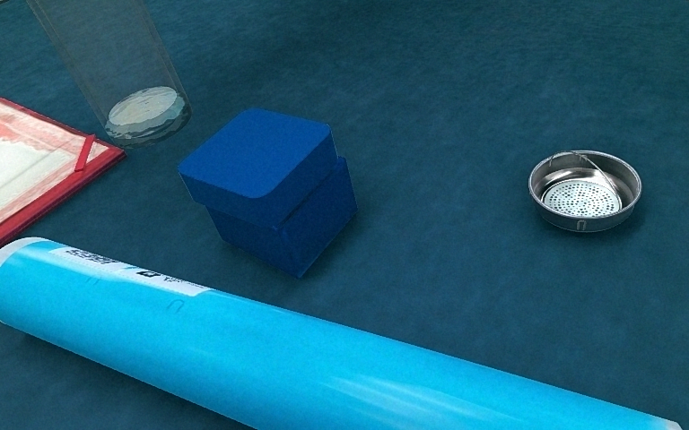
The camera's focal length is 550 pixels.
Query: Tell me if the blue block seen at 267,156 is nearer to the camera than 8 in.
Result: no
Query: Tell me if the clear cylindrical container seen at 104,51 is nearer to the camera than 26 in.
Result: yes
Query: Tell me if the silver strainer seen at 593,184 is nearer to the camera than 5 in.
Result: no
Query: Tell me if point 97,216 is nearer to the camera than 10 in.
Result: no
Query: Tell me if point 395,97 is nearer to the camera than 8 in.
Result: no
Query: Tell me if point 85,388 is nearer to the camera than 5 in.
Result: no
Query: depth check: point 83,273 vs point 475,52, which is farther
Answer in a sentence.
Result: Point 475,52 is the more distant one.
